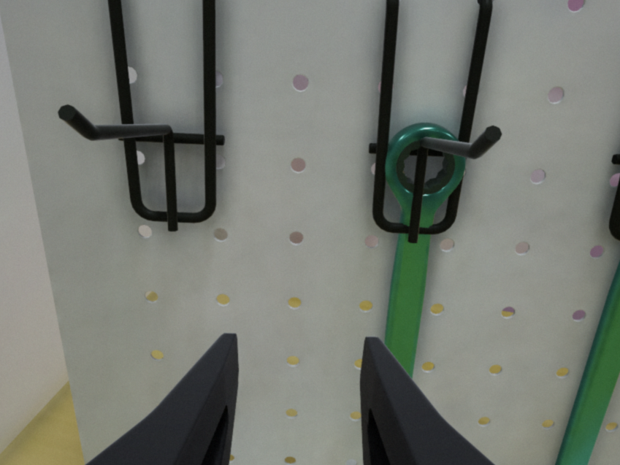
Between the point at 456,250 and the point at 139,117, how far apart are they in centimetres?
11.3

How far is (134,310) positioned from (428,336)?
0.109m

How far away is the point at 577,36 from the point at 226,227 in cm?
12.3

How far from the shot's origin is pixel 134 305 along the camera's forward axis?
18.3 centimetres

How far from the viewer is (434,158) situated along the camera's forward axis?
0.157m

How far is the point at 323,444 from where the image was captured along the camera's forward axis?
208 millimetres

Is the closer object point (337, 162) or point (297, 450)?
point (337, 162)

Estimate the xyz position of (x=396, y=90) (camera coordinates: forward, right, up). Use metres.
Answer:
(0.149, 0.026, 0.043)

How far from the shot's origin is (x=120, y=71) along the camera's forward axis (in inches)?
5.69

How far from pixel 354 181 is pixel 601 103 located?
7.9 centimetres

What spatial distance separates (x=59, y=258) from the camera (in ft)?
0.578

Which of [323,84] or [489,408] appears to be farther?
[489,408]

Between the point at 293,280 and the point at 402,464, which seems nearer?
the point at 402,464

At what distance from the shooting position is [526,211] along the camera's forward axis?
0.163m

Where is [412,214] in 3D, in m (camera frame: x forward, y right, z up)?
(0.157, 0.033, 0.006)

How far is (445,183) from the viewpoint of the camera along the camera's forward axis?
154 mm

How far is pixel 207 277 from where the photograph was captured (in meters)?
0.177
